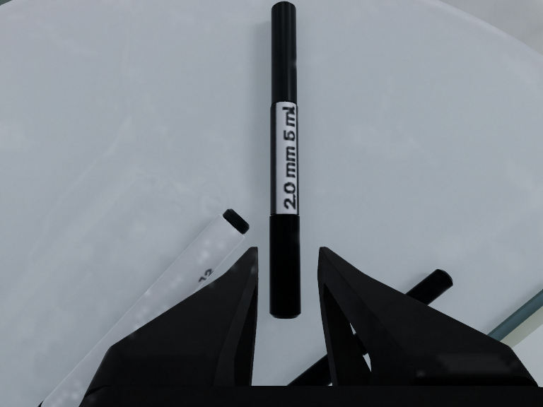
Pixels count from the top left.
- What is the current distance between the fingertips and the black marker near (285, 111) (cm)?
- 6.3 cm.
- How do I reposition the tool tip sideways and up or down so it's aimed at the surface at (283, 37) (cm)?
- Left by 0.1 cm and up by 7.7 cm.
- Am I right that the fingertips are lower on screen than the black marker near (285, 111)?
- Yes.
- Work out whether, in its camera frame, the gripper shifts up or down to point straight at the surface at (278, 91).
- Up.
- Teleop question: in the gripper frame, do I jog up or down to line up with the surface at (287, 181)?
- Up.
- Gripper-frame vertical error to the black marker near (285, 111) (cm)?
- Up by 4.9 cm.
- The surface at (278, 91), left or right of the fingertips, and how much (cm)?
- Left by 0.3 cm.
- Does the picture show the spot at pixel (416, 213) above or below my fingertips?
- Above.
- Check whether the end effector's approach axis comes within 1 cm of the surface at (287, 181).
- No.
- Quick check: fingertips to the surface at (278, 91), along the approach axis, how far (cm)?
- 4.7 cm.
